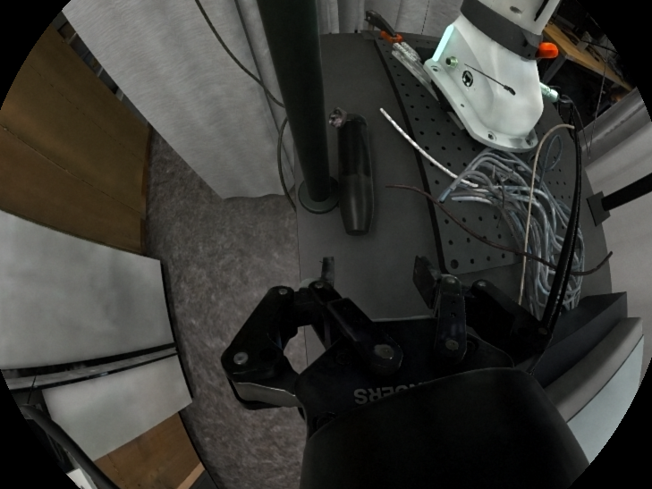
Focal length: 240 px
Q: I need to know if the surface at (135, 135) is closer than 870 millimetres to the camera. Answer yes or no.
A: No.
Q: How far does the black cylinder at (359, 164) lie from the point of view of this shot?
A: The black cylinder at (359, 164) sits about 250 millimetres away.
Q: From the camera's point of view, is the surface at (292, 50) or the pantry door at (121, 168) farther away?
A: The pantry door at (121, 168) is more distant.
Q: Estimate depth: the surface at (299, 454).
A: Roughly 1027 millimetres.
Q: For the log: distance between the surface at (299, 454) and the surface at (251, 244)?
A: Roughly 1285 millimetres in a straight line.
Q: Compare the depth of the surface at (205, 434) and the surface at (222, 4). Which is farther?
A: I think the surface at (205, 434).
